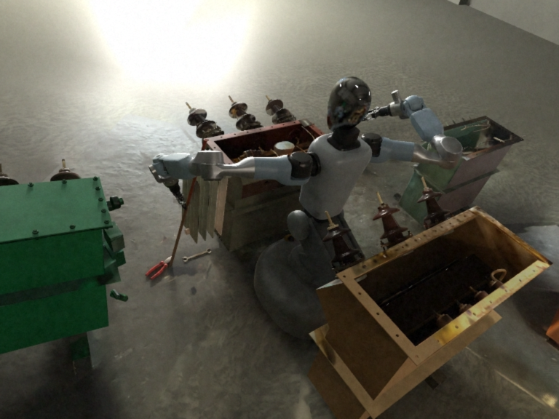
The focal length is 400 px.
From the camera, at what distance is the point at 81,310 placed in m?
1.695

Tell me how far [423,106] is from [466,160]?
2.259 ft

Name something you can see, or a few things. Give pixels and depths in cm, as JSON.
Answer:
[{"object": "brown transformer box", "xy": [456, 285], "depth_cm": 167.7}, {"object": "green transformer tank", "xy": [63, 213], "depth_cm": 141.0}, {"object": "brown rod", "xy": [180, 233], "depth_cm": 214.5}]

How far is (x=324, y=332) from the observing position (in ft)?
5.504

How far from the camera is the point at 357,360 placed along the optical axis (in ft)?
4.968

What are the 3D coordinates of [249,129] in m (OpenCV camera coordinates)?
(-0.174, -0.464, 2.311)

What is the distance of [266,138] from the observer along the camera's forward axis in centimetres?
233.4

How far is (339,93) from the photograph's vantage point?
1.539 m

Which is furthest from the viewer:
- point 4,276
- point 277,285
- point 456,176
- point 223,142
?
point 456,176

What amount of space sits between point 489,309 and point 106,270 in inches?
57.21

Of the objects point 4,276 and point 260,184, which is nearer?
point 4,276

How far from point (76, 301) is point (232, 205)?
86.5 cm

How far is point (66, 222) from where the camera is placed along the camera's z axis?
4.538 ft

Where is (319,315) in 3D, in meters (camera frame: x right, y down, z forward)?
(0.195, 0.511, 1.934)

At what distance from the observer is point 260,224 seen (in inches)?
92.87

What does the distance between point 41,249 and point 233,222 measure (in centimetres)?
99.1

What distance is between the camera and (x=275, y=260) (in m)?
2.119

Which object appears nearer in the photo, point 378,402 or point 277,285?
point 378,402
